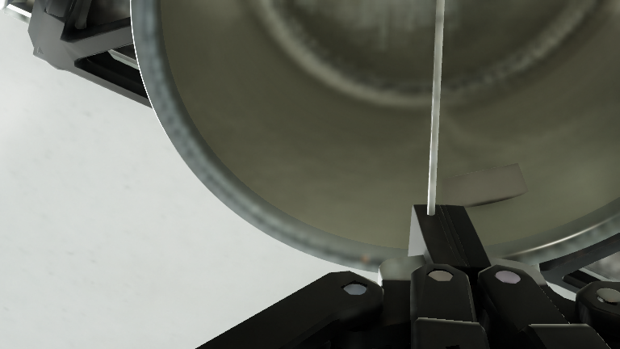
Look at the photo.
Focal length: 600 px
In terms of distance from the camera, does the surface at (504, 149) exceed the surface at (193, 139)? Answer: yes
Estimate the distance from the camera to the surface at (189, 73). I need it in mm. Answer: 185
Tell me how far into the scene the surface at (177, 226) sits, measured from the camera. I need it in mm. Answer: 428
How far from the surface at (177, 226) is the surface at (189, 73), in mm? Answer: 259
